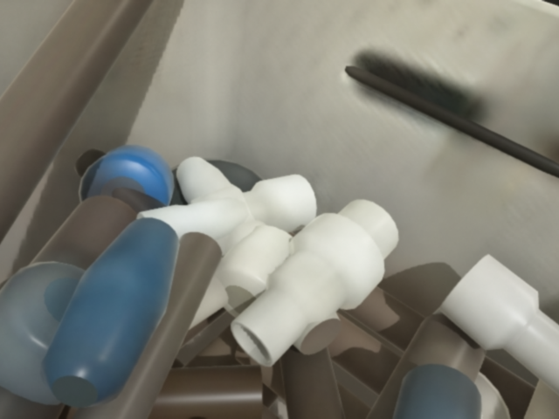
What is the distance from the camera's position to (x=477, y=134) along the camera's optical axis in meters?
0.191

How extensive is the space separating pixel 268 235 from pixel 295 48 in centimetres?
9.6

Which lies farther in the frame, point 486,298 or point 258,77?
point 258,77

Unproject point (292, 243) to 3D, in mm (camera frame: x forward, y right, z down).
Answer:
(187, 5, 14)

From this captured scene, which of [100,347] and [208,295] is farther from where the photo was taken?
[208,295]

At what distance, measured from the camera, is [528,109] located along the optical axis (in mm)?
176

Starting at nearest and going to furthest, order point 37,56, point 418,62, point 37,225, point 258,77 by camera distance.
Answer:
point 37,56 → point 418,62 → point 37,225 → point 258,77

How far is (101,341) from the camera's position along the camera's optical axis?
0.330 ft

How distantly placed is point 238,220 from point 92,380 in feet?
0.366

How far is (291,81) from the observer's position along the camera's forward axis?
0.241 m

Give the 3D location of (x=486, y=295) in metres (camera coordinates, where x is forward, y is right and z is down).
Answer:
(0.175, 0.077, 0.032)

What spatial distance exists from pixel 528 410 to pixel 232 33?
0.719 ft

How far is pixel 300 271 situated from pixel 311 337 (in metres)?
0.024

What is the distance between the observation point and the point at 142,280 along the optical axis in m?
0.118

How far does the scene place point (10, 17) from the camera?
17.8cm

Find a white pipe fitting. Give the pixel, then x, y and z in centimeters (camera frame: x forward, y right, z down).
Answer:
[272,279], at (17.3, -0.3, 2.5)

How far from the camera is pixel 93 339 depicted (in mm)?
100

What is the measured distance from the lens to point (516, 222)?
197 mm
